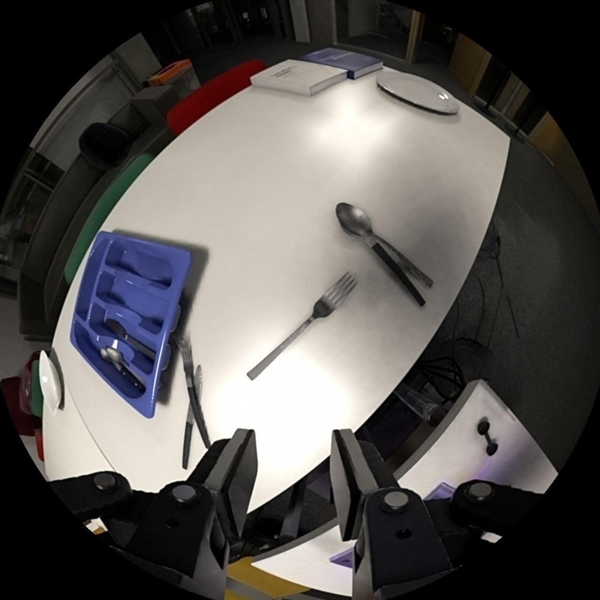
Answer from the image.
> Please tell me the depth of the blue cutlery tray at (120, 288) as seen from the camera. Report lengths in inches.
About 13.4 inches.
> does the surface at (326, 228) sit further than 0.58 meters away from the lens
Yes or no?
No.
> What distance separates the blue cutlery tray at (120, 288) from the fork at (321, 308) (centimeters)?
About 41.2 centimeters.
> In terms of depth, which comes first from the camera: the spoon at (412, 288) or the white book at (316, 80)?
The spoon.
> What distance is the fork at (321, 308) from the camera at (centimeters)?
About 28.8 centimeters.
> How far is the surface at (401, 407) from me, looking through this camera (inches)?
About 25.1 inches.
